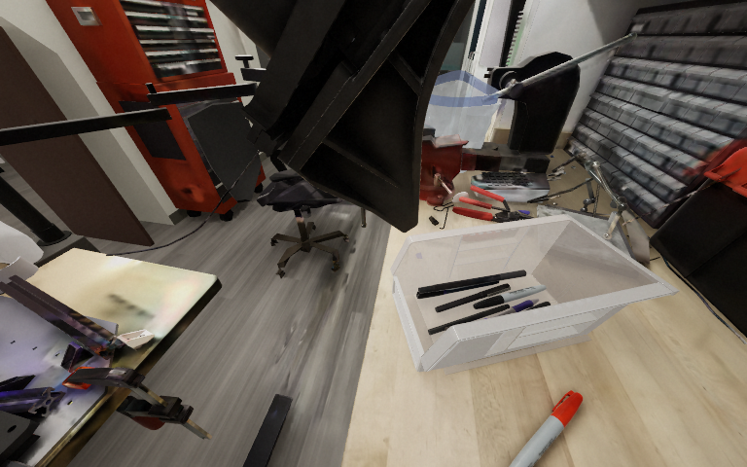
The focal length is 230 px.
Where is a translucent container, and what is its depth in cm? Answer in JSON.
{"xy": [578, 295], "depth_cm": 34.2}
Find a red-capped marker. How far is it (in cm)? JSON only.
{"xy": [534, 454], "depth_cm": 22.9}
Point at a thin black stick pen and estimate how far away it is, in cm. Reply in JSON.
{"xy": [432, 331], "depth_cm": 32.6}
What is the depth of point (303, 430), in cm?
97.2
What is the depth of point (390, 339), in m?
0.329
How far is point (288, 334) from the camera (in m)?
1.286
